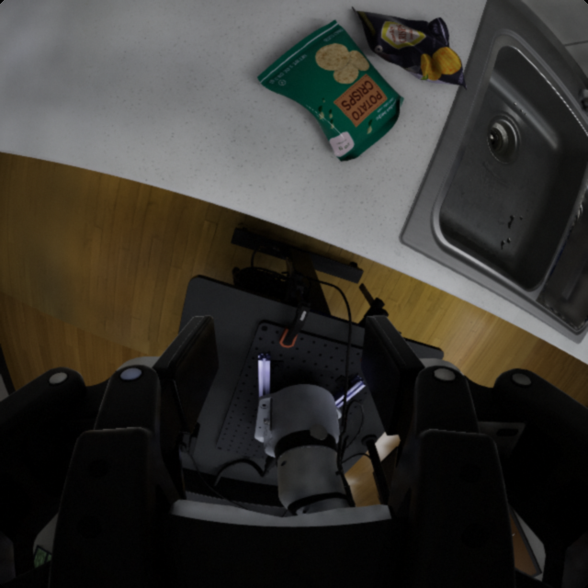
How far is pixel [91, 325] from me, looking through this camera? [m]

about 1.399m

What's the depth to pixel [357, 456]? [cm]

about 78.0cm

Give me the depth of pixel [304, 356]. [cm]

about 56.9cm

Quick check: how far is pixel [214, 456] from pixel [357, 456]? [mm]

about 443mm

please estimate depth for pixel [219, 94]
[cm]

about 30.0cm

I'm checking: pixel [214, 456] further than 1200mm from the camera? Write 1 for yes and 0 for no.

0

